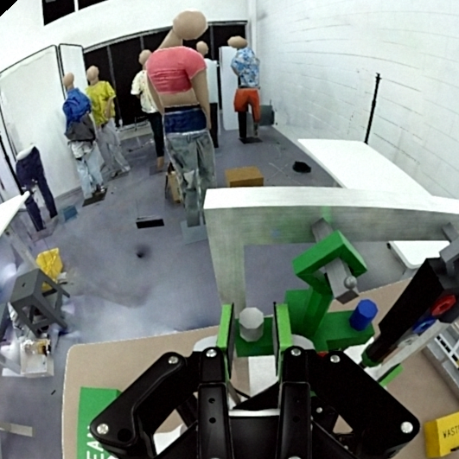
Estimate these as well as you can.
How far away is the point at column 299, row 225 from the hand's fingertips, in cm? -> 6.7 centimeters
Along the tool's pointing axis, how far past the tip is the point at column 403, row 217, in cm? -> 0.6 centimeters
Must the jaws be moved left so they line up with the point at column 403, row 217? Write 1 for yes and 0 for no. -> 0
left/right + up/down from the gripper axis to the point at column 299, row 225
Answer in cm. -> right by 2.6 centimeters, then up by 6.2 centimeters
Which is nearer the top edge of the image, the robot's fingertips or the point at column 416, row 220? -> the point at column 416, row 220
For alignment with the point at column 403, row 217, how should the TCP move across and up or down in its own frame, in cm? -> right by 9.5 centimeters, then up by 7.0 centimeters
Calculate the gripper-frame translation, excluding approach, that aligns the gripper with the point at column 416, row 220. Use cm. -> right by 10.8 centimeters, then up by 6.8 centimeters
